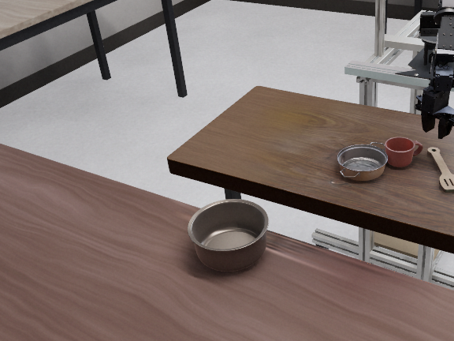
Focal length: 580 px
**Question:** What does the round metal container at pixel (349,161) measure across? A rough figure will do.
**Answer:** 0.10m, roughly.

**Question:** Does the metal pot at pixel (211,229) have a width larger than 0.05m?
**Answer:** Yes.

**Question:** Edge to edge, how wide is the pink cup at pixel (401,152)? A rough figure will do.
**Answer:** Maybe 0.08m.

